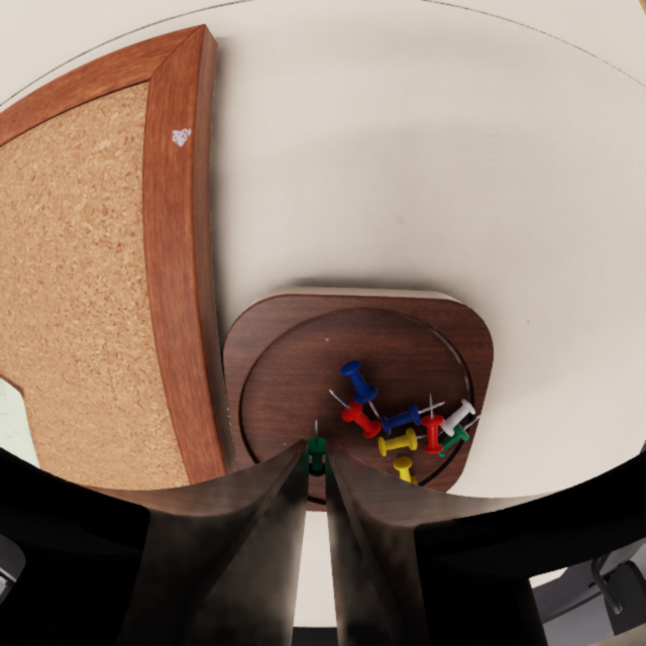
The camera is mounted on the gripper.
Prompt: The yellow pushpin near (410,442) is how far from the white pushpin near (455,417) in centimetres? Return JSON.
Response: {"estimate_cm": 1.8}

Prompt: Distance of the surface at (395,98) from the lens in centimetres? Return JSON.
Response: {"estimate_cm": 8.6}

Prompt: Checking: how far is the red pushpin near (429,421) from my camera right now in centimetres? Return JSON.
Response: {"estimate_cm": 9.8}

